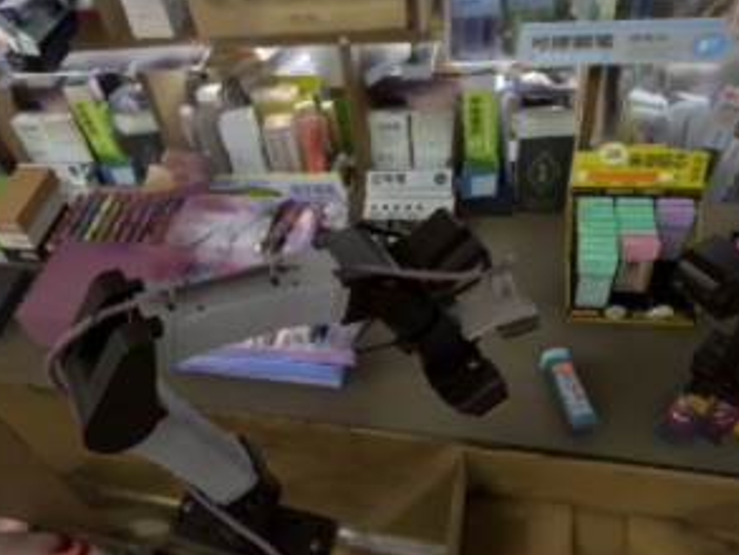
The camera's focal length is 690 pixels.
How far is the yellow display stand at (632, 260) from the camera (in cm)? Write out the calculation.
Physical size: about 24.7 cm
Edge pixels: (628, 325), (640, 143)
Size in pixels = sqrt((640 - 628)^2 + (325 - 143)^2) = 182 px
Distance = focal length * physical size / size in pixels = 690 * 24.7 / 182 = 93.6 cm
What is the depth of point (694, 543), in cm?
88.3
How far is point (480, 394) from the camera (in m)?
0.71
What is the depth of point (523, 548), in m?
0.92
